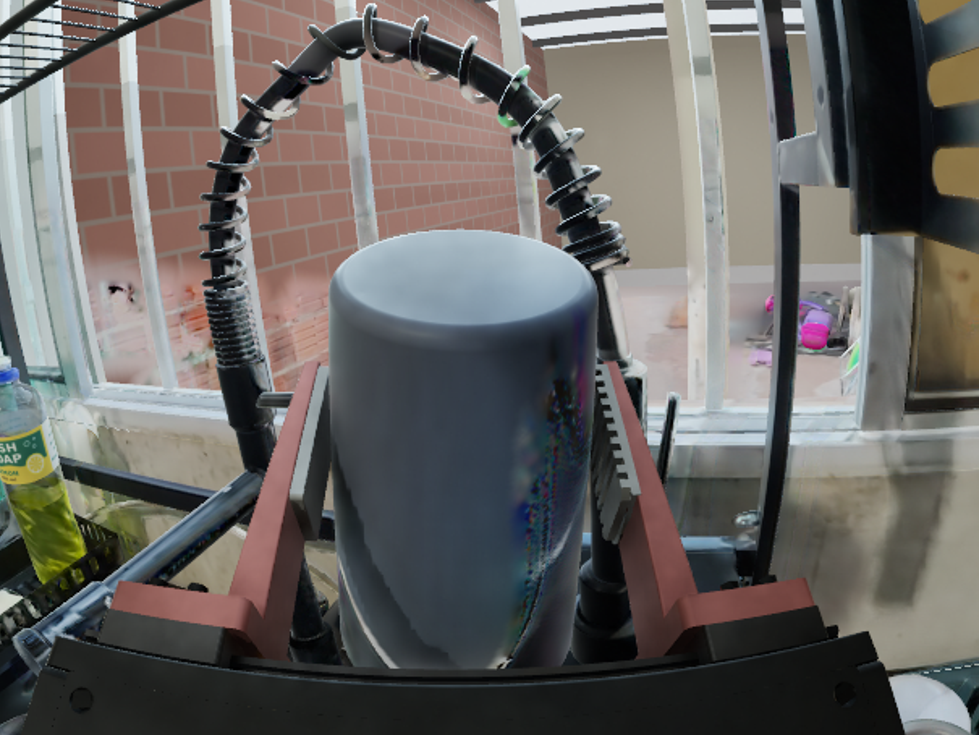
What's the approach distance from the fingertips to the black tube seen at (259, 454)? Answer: 10.5 centimetres.
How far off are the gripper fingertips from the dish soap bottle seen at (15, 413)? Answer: 44.3 centimetres.
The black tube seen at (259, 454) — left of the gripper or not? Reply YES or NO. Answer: YES.
